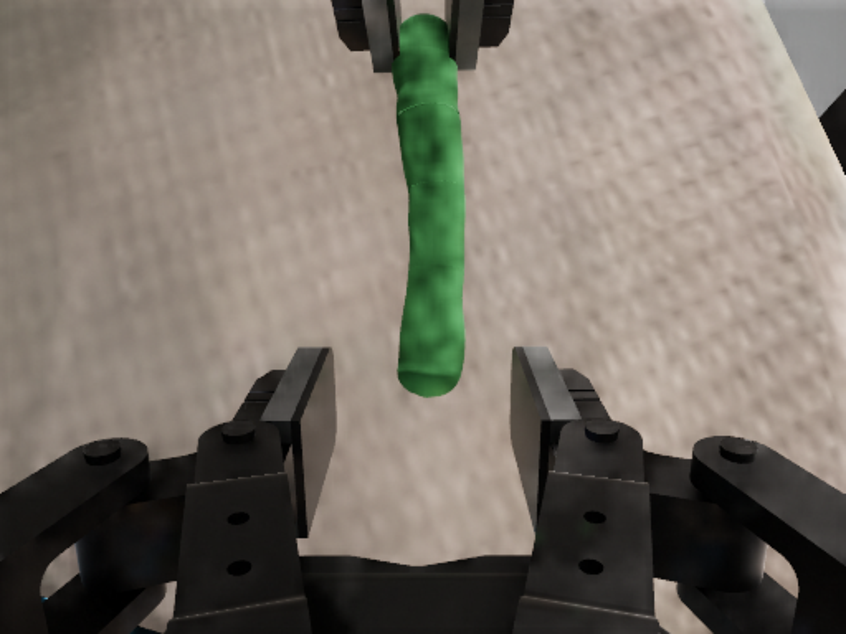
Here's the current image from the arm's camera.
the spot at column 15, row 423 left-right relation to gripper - left
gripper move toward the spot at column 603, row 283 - right: 5.4 centimetres, then up: 0.3 centimetres, then forward: 7.9 centimetres
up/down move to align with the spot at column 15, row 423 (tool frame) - down: 3.3 centimetres
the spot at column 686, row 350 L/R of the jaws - right
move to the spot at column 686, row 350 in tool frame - right: 7.7 centimetres, then down: 1.5 centimetres, then forward: 6.7 centimetres
